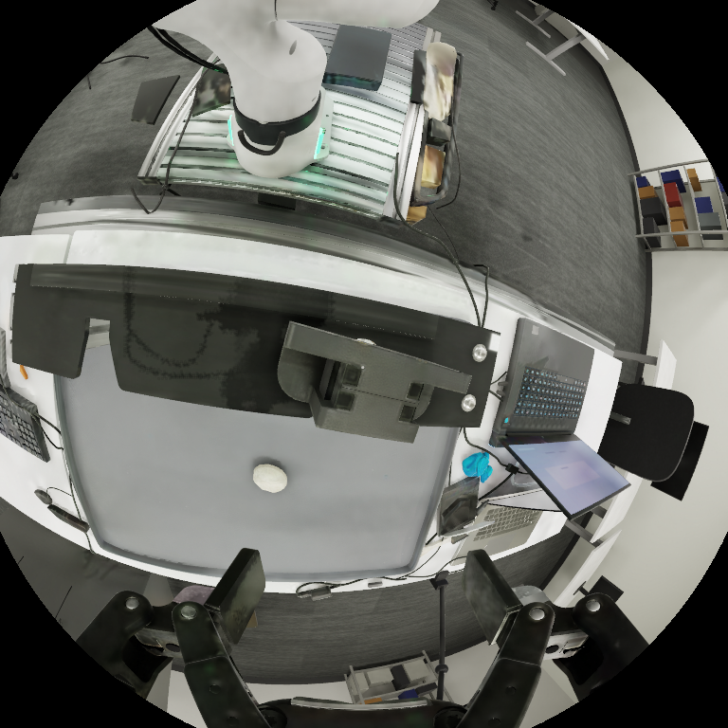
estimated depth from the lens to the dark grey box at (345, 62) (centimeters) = 31.1
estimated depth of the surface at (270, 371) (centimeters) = 15.8
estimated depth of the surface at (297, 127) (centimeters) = 25.9
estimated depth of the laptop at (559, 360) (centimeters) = 55.8
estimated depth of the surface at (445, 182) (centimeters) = 44.3
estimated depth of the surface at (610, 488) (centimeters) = 39.1
